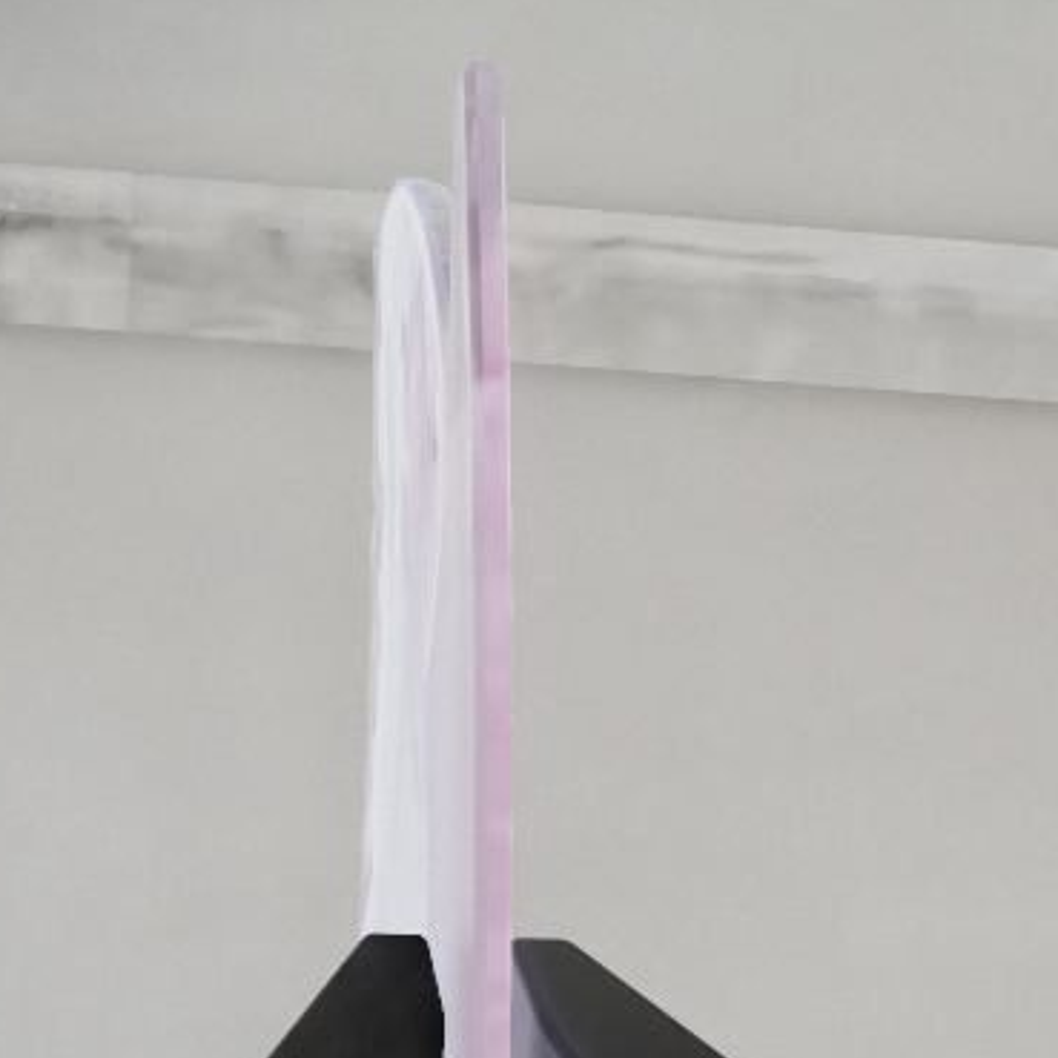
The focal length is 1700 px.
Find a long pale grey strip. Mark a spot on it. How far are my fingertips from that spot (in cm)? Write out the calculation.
Where the fingertips would meet: at (449, 1011), depth ≈ 11.2 cm
Long pale grey strip: at (672, 291), depth ≈ 32.2 cm
Forward = object depth - fingertip depth = 32.2 - 11.2 = 21.0 cm
Right of the fingertips ≈ 5.7 cm
Down from the fingertips ≈ -9.4 cm
Straight-line distance = sqrt(forward^2 + right^2 + down^2) = sqrt(21.0^2 + 5.7^2 + (-9.4)^2) = 23.7 cm
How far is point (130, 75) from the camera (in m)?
0.266
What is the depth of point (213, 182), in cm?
30.4
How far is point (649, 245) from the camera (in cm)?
31.6
